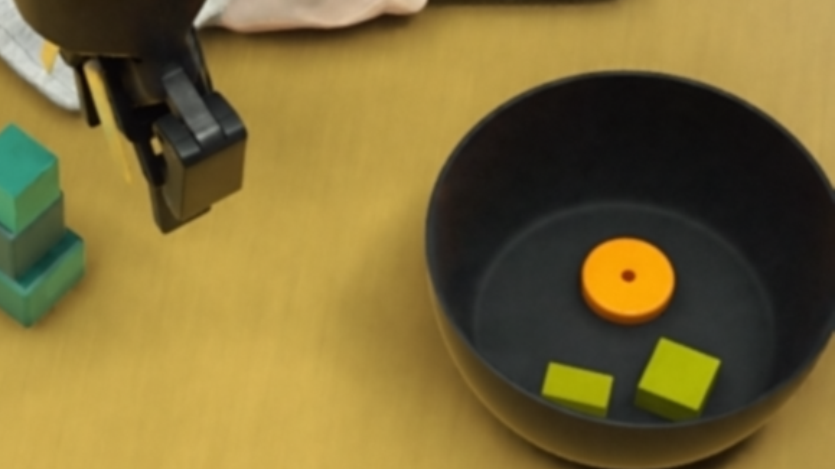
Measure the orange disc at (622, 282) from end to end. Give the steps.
Actual size ≈ 3.8 cm
Opposite edges: (581, 282), (673, 282)
Size in the image = 673 − 581 = 92 px
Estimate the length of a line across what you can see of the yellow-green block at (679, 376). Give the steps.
Actual size ≈ 2.9 cm
Opposite edges: (663, 416), (690, 349)
Size in the image = √((690 − 663)² + (416 − 349)²) = 72 px
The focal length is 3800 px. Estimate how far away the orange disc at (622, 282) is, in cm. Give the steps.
Distance from the camera = focal length × actual size / size in the image = 3800 × 3.8 / 92 = 157.0 cm
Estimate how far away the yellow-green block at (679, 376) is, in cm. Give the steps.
Distance from the camera = focal length × actual size / size in the image = 3800 × 2.9 / 72 = 153.1 cm
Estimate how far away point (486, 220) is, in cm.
157.8
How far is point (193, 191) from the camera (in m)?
1.37
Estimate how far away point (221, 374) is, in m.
1.56
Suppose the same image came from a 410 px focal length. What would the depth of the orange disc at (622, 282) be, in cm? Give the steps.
Distance from the camera = focal length × actual size / size in the image = 410 × 3.8 / 92 = 16.9 cm
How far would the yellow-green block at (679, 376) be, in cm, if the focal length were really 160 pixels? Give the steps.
Distance from the camera = focal length × actual size / size in the image = 160 × 2.9 / 72 = 6.4 cm
